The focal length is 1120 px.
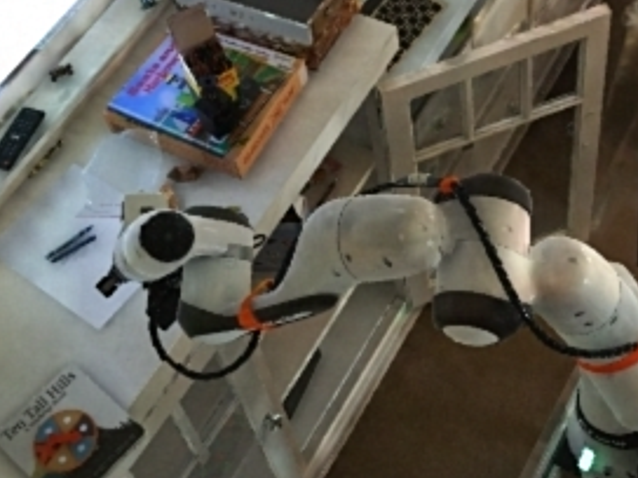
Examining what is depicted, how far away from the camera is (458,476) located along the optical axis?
2754 mm

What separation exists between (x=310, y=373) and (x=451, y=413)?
0.37 m

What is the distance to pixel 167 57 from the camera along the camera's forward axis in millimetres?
2060

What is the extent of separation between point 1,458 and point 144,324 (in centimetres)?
29.1

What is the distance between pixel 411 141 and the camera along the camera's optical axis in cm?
232.2

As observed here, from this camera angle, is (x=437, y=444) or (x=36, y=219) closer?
(x=36, y=219)

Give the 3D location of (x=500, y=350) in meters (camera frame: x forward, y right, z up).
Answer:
(2.917, 0.469, -0.284)

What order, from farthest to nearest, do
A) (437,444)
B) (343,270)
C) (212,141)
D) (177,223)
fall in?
(437,444), (212,141), (177,223), (343,270)

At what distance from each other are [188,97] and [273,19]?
0.20 metres

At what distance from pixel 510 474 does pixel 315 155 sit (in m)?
1.12

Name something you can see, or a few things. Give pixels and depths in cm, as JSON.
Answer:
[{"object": "blue picture book", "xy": [170, 90], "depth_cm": 201.5}]

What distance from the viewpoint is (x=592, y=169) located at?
8.695 ft

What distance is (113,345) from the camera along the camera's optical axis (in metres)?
1.82

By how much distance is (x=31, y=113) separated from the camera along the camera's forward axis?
199.2cm

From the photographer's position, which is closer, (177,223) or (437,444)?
(177,223)

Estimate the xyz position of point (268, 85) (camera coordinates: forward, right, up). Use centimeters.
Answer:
(198.9, -8.9, 27.4)

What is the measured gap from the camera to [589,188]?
271.6cm

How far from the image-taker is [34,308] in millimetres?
1884
